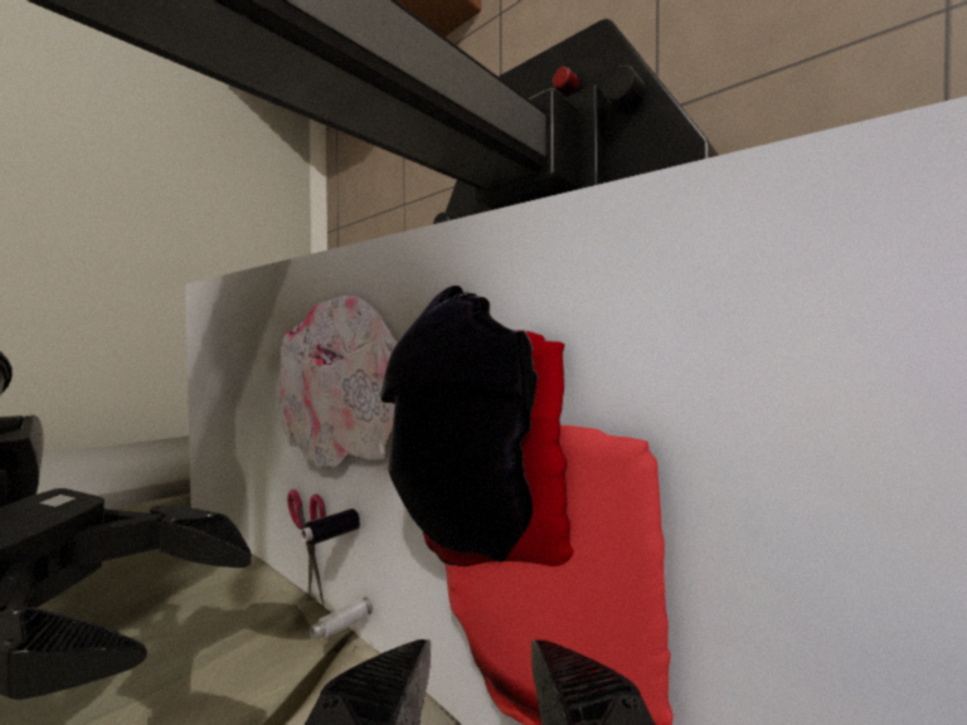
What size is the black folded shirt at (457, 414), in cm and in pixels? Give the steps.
Real size ≈ 18.8 cm
Edge pixels: (452, 549), (462, 289)
Size in pixels = √((462 − 452)² + (549 − 289)²) = 260 px
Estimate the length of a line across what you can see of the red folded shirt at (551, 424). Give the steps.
Real size ≈ 14.5 cm
Edge pixels: (538, 563), (559, 341)
Size in pixels = √((559 − 538)² + (563 − 341)²) = 223 px
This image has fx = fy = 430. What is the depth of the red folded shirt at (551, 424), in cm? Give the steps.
Depth = focal length × real size ÷ size in pixels = 430 × 14.5 ÷ 223 = 28.0 cm
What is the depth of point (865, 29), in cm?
74.6
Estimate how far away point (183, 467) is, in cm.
119.4
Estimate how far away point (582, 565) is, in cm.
26.6
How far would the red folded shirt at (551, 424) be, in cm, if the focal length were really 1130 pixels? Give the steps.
Depth = focal length × real size ÷ size in pixels = 1130 × 14.5 ÷ 223 = 73.5 cm
